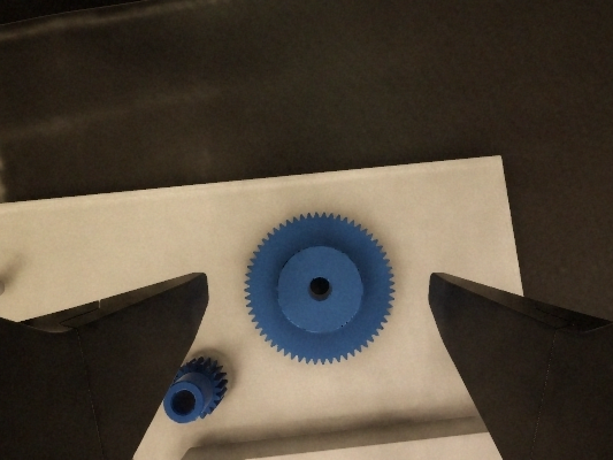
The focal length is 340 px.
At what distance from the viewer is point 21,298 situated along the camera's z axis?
153mm

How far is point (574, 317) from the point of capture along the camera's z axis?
6.1cm

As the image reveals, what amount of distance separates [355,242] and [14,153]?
16.7 centimetres

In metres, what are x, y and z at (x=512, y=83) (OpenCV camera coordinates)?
(0.102, -0.072, 0.161)

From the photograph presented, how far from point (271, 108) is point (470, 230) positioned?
10.9cm

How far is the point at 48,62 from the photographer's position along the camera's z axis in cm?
16.9

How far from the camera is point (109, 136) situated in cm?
16.5

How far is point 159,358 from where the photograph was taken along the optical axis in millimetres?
82

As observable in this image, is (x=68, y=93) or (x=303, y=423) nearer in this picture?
(x=303, y=423)

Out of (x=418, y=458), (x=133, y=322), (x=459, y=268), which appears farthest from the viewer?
(x=459, y=268)

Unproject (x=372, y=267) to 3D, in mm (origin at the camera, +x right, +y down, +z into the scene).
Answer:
(27, 16, 138)

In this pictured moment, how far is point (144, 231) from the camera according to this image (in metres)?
0.154

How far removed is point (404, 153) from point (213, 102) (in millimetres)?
95

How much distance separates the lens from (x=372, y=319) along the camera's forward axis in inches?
5.37

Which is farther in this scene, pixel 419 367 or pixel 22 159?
pixel 22 159

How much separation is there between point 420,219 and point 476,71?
0.266 feet

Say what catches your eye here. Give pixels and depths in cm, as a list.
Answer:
- large blue gear (297, 255): 12.9 cm
- small blue gear (207, 389): 13.1 cm

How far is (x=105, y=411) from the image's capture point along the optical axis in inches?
2.60
